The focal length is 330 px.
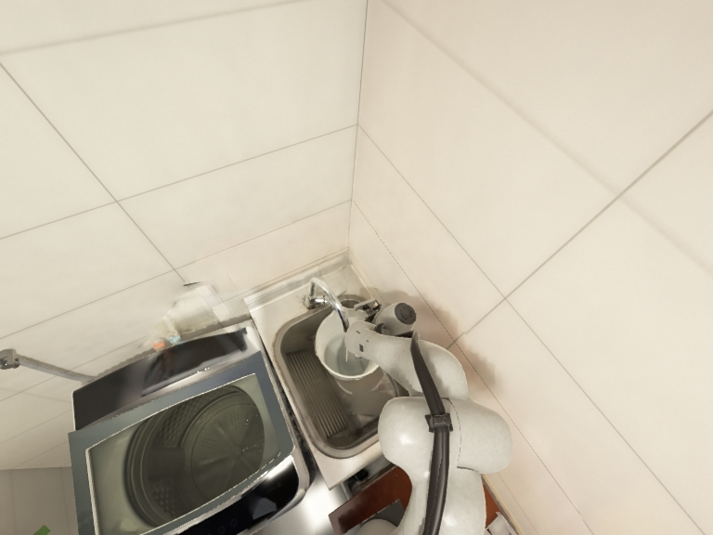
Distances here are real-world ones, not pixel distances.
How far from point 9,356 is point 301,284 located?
0.873 m

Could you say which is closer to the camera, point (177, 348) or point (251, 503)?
point (251, 503)

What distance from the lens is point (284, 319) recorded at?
132.1 centimetres

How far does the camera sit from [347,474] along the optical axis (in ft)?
3.520

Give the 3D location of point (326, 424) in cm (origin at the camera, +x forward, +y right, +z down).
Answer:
(122.9, -11.3, 58.6)

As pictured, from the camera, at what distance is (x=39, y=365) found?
0.958 metres

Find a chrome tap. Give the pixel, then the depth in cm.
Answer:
(311, 299), 125.9 cm

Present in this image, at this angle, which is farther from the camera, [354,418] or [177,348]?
[354,418]

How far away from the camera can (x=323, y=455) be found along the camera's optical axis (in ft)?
3.588

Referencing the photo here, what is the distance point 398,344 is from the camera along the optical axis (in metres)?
0.712

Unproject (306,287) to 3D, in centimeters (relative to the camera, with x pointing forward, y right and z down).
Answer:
(139.8, -21.2, 8.5)

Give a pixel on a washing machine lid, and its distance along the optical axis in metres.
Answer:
[220, 423], 1.056 metres

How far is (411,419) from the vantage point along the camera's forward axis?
0.502 metres

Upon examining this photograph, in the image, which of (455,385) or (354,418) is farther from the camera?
(354,418)

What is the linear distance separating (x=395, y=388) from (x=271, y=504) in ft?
2.039

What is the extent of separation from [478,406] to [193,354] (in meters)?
0.948

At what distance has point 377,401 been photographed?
1.370 meters

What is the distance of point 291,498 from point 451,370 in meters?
0.763

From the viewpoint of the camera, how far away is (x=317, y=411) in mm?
1241
